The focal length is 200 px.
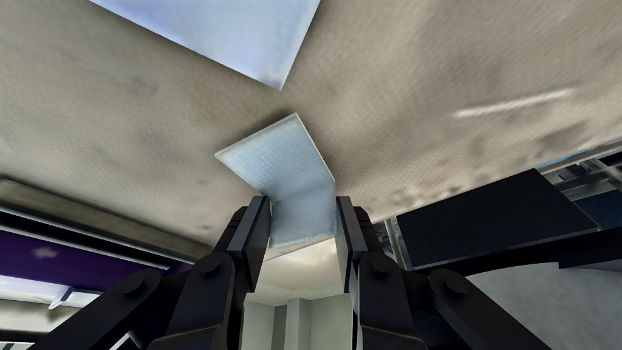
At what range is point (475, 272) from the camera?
0.618 feet

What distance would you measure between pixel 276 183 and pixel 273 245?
0.113 feet

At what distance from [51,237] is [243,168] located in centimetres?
13.8

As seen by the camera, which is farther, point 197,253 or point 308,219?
point 197,253

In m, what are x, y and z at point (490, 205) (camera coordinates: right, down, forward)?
(0.181, 0.031, 0.201)

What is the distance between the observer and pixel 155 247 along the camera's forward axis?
142 millimetres

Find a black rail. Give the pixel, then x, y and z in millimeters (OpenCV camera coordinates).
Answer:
(98, 237), at (-135, 40, 127)

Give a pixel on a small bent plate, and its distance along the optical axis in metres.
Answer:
(296, 175), 0.091 metres

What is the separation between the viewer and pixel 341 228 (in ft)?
0.265

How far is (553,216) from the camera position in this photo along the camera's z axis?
0.169 m

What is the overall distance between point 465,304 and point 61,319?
584 millimetres

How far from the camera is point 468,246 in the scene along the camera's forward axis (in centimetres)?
19.5

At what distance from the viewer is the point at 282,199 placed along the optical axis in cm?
10.4

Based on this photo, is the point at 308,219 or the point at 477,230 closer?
the point at 308,219

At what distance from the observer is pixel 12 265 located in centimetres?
12.7

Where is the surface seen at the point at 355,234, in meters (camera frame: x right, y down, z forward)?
(0.016, 0.022, 0.073)

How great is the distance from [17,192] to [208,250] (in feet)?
0.355

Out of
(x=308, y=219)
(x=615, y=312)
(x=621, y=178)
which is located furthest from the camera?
(x=621, y=178)

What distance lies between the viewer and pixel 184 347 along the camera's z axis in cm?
3.8
